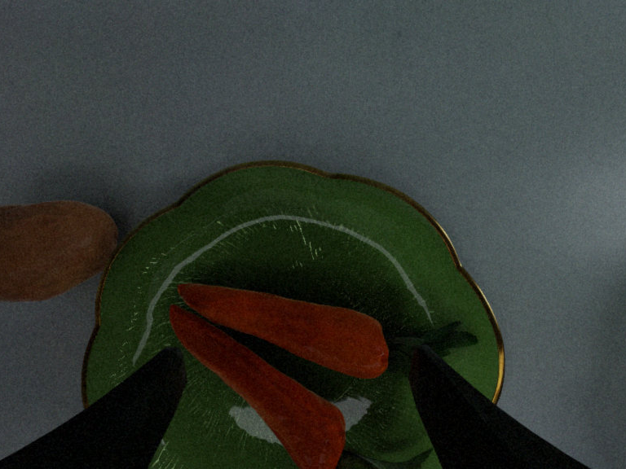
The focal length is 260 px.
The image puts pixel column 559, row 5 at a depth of 0.176 meters.
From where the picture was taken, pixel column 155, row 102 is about 0.192 meters away.
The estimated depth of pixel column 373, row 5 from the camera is 0.182 meters.
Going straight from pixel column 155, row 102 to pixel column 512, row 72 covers 0.252 meters.
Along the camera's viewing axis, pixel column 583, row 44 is 0.176 meters out.
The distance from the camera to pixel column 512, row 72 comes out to 0.179 meters.
